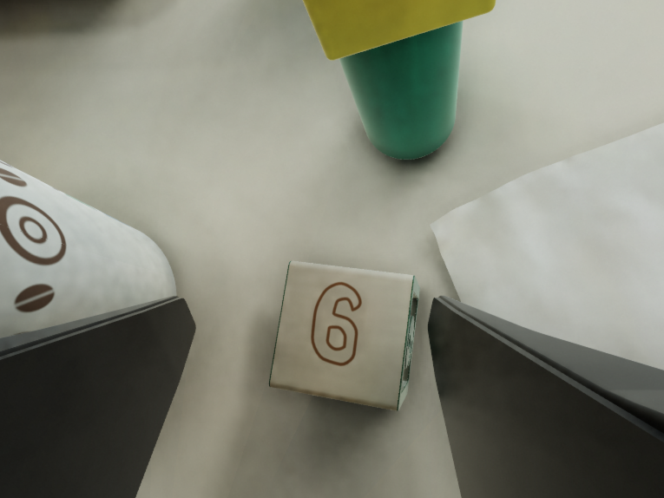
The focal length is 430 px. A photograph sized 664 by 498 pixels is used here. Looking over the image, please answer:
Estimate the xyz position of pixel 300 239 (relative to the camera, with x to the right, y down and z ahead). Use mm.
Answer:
(-10, -3, 137)

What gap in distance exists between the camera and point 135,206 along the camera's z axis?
0.154m

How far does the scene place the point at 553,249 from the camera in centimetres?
11.7

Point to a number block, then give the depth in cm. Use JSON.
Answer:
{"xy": [372, 344], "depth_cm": 9.5}

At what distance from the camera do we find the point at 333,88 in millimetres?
144

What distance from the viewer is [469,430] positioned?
0.070m

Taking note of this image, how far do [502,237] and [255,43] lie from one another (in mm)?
108

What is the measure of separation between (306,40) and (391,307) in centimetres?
10.3

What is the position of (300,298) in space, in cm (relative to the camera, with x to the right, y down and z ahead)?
(-0.7, 1.2, 10.1)

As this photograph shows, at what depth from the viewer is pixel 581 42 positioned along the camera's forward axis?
12.7 centimetres

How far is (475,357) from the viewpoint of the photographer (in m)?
0.065

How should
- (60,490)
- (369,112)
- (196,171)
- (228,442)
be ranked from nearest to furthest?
(60,490), (369,112), (228,442), (196,171)

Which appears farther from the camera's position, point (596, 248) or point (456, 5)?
point (596, 248)

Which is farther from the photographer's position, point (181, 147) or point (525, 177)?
point (181, 147)

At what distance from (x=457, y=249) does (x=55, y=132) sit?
154mm

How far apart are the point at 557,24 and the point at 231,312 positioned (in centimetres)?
13.5

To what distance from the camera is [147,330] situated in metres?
0.081

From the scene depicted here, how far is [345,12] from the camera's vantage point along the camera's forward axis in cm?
6.5
